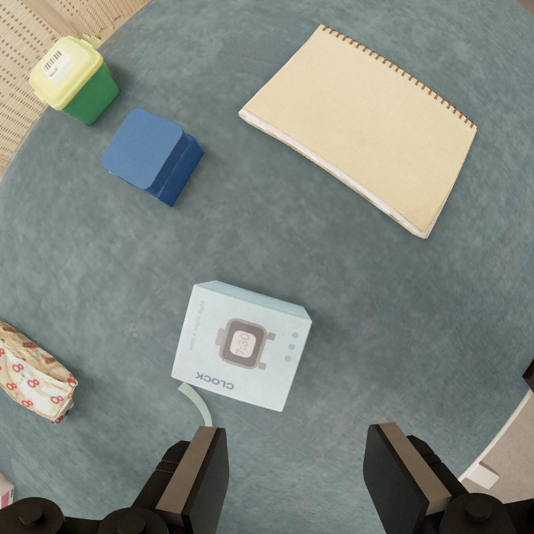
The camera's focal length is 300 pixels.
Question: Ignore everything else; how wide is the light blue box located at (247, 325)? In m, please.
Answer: roughly 0.081 meters

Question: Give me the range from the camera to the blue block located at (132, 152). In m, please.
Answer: Around 0.211 meters.

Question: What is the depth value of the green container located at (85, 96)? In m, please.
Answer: About 0.226 meters from the camera.

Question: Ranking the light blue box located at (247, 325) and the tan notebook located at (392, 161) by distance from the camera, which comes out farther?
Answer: Looks like the tan notebook.

